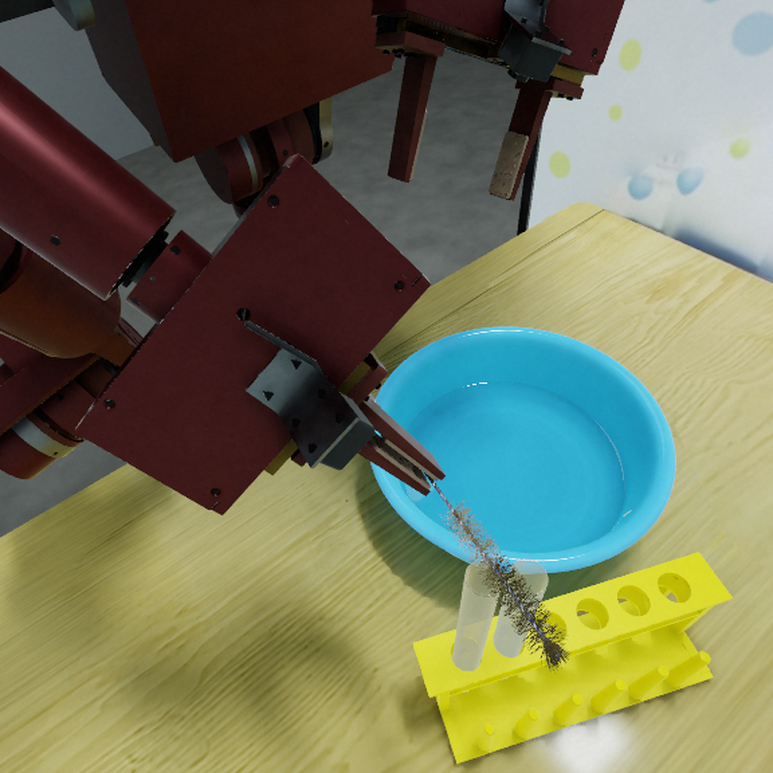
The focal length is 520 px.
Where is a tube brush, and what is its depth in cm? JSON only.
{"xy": [550, 651], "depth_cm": 18.9}
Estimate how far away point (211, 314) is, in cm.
20.4
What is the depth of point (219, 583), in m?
0.508
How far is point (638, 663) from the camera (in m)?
0.412
